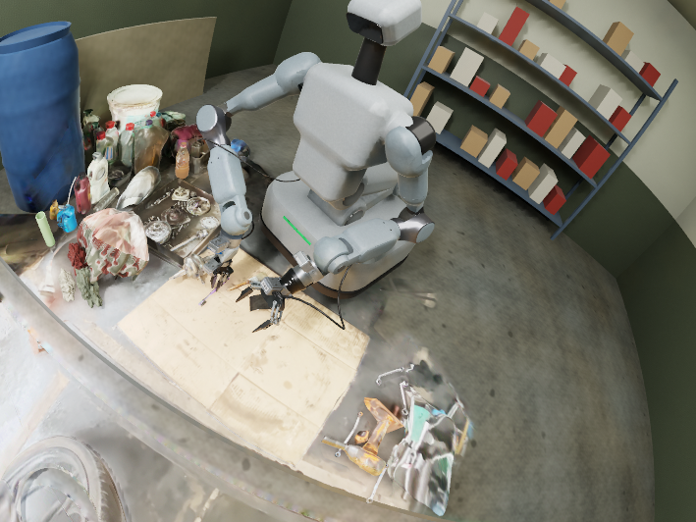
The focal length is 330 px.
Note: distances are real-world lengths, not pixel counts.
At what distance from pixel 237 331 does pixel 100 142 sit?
43.10 inches

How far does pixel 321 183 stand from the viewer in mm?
970

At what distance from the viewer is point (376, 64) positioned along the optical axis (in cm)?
74.1

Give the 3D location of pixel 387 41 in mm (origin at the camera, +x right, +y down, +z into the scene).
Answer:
(95, -521, 653)

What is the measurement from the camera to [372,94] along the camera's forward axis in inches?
29.26

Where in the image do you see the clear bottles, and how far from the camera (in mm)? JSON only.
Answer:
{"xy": [123, 149], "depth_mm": 1235}

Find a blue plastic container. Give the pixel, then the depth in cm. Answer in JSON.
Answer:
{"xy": [20, 92], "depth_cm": 62.1}

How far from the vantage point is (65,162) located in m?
0.96

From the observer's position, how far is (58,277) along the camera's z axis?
872mm

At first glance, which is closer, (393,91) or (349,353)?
(393,91)

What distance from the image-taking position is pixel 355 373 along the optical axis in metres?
1.12

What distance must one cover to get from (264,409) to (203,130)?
899 millimetres

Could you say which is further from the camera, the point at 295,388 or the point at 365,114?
the point at 295,388

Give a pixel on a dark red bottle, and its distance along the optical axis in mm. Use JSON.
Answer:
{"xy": [80, 185], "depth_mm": 1007}

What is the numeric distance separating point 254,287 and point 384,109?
1.876 feet

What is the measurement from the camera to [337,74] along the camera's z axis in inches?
30.59

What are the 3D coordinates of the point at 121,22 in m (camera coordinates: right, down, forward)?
(-1.322, -1.418, 1.225)

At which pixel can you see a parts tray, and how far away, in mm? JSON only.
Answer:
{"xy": [188, 248], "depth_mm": 1202}

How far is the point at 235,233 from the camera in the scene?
0.96 metres

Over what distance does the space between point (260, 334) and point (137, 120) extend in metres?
1.21

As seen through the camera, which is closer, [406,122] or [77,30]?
[406,122]
